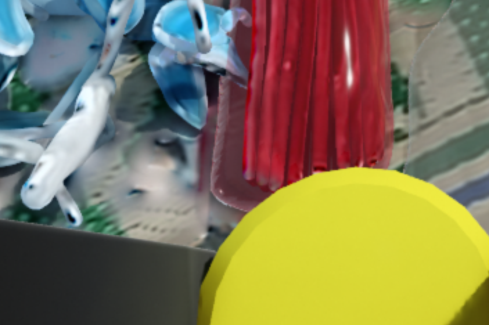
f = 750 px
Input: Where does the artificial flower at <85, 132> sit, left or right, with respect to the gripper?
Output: Left
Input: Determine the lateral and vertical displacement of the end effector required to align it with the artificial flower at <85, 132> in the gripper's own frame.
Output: Left: 110 mm; down: 21 mm
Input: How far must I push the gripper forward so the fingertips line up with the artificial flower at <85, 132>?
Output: 226 mm
